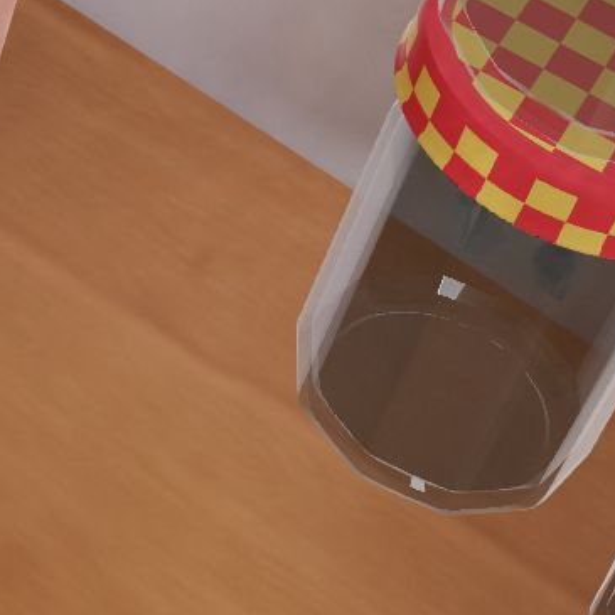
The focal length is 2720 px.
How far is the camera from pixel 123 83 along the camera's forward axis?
64.8cm

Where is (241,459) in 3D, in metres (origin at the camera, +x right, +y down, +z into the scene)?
(-0.014, 0.032, 0.578)

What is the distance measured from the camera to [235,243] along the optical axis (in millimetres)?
622

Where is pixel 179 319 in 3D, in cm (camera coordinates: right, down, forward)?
(-2.8, 0.3, 60.0)

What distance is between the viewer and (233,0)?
636 mm

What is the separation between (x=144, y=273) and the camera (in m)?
0.61

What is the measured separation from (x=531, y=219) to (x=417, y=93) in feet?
0.11

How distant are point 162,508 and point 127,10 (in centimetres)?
14.6

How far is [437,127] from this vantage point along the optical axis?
1.707 ft

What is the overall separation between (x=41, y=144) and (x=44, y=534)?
0.11 metres

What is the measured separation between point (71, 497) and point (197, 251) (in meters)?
0.08

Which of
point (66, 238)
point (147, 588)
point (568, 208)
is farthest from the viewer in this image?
point (66, 238)

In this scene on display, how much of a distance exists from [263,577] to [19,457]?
56 millimetres

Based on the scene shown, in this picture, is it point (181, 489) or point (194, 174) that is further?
point (194, 174)

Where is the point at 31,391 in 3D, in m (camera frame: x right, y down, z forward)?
(-0.058, 0.018, 0.573)

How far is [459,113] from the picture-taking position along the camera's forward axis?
1.688ft

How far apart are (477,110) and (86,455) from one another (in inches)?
4.56

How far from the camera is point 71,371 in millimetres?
580

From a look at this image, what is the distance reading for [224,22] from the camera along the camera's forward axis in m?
0.64

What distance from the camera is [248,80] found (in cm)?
64.6

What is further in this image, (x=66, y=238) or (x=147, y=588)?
(x=66, y=238)

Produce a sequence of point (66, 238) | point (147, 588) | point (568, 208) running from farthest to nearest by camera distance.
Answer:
1. point (66, 238)
2. point (147, 588)
3. point (568, 208)
